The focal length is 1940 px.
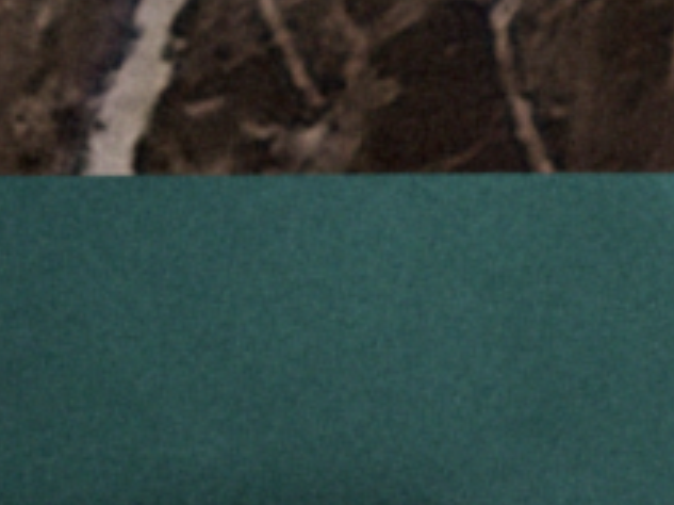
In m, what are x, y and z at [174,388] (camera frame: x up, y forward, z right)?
(-0.009, 0.121, -0.010)

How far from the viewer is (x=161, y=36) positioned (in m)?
0.323

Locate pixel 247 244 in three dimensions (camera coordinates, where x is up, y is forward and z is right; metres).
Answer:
(0.001, 0.126, -0.006)

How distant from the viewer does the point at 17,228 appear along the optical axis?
12.6 cm

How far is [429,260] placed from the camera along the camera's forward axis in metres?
0.126

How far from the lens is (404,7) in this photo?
327 mm

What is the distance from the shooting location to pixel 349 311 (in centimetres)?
12.4

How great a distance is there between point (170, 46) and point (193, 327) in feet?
0.677

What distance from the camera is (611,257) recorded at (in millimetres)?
126

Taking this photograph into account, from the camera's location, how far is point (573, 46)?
13.28 inches

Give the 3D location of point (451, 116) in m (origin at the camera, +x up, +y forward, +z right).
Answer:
(0.024, 0.344, 0.020)

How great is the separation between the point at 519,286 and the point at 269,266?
1.6cm

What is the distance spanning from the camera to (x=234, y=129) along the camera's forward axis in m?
0.339

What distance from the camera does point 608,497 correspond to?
4.65 inches
